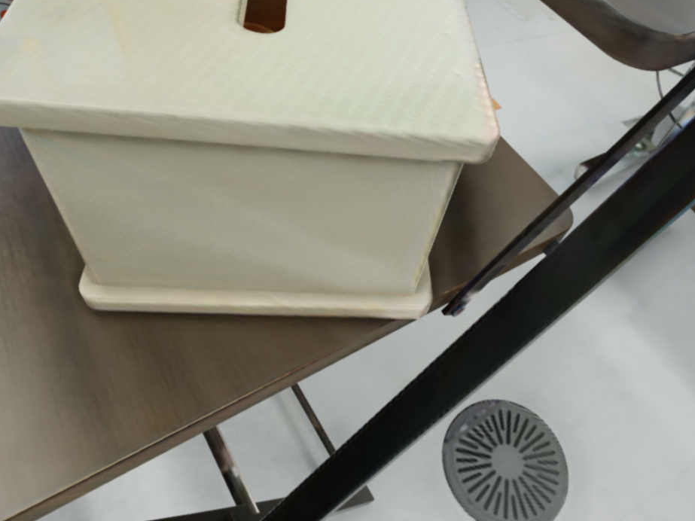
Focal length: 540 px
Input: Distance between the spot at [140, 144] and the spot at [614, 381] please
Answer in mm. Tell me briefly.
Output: Looks like 1087 mm.
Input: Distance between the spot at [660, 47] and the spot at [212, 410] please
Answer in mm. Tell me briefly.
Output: Looks like 218 mm.
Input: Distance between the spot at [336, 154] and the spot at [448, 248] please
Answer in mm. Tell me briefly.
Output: Looks like 123 mm.
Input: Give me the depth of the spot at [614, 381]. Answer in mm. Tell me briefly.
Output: 1034 mm or so.
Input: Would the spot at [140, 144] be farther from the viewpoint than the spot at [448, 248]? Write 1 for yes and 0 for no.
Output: 0
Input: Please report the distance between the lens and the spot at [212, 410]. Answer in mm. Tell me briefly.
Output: 218 mm from the camera.
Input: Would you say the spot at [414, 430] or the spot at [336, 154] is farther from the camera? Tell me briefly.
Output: I think the spot at [414, 430].
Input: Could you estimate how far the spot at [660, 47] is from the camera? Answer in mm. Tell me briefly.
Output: Around 185 mm.
